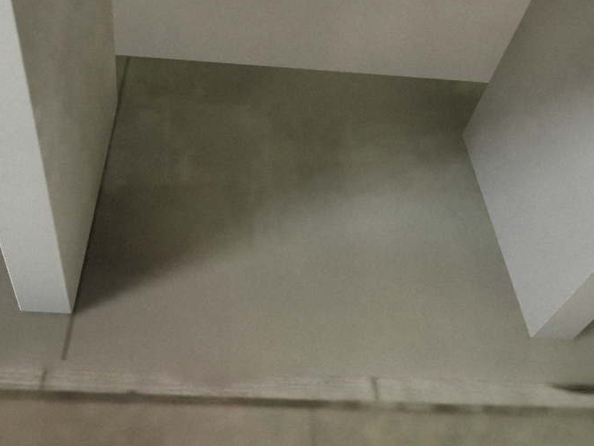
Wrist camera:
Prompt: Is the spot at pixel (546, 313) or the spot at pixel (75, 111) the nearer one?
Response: spot at pixel (75, 111)

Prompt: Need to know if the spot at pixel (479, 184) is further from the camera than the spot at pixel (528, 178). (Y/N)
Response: Y

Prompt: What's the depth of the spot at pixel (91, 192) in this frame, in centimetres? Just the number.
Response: 103.8

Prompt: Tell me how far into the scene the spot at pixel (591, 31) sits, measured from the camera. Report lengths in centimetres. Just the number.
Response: 96.1

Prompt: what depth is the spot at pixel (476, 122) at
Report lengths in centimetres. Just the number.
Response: 133.8

